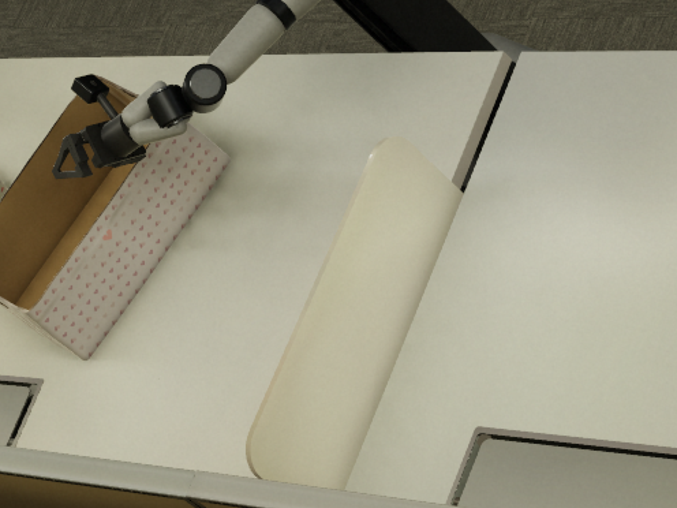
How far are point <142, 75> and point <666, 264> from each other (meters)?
About 1.25 m
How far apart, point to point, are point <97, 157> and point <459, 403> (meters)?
About 0.69 m
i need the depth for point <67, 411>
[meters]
About 4.61 m
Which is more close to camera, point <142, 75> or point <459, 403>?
Point <459, 403>
